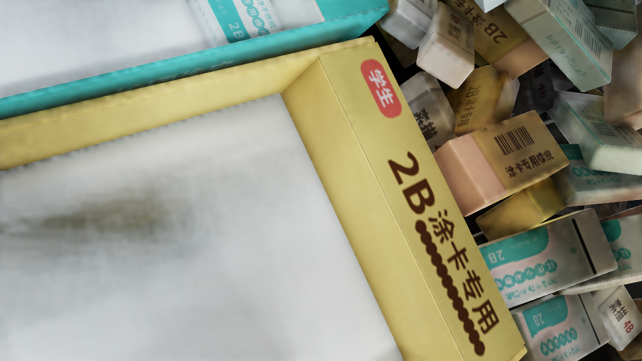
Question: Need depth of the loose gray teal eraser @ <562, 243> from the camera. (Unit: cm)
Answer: Estimated at 19.8 centimetres.

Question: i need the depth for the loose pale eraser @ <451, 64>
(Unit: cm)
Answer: I'd estimate 18.4 centimetres.

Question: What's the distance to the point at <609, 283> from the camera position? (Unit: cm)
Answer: 20.7 centimetres from the camera.

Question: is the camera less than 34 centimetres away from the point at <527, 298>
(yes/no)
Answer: Yes

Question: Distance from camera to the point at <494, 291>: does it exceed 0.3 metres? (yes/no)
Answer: No

